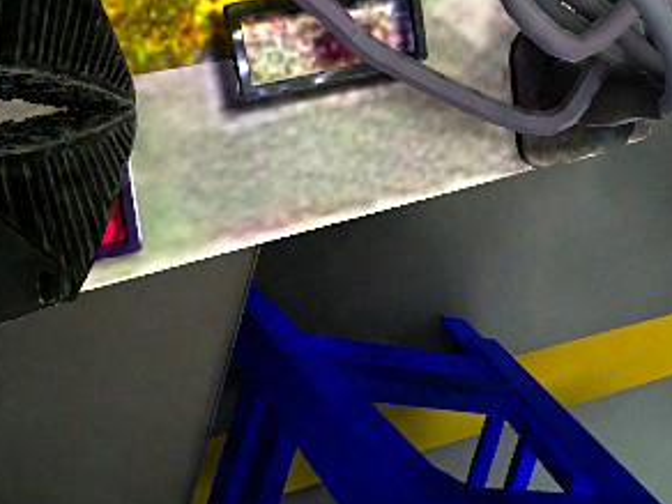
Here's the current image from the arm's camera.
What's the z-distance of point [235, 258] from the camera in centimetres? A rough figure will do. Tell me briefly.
About 90 centimetres from the camera.

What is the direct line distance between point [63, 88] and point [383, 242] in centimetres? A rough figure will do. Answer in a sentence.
I get 114 centimetres.

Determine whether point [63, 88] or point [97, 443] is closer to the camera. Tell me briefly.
Should be point [63, 88].

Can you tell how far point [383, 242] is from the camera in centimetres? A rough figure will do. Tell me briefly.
Maybe 132 centimetres.

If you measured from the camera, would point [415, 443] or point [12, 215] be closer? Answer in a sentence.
Point [12, 215] is closer.

